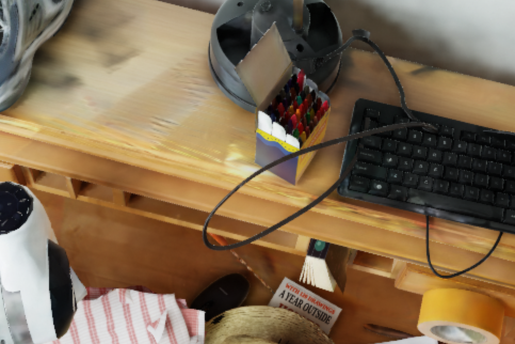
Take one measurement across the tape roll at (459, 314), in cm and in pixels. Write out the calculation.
Actual span: about 11.5 cm
Opposite edges: (420, 310), (501, 325)
Apparent span = sqrt((501 - 420)^2 + (325 - 310)^2) = 82 px
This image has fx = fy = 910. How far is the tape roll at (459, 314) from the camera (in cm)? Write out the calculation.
Depth = focal length * actual span / apparent span = 910 * 11.5 / 82 = 127.6 cm
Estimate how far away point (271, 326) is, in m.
1.411
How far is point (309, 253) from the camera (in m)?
1.217
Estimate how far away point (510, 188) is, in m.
1.090
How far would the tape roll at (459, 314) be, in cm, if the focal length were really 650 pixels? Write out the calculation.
Depth = focal length * actual span / apparent span = 650 * 11.5 / 82 = 91.2 cm
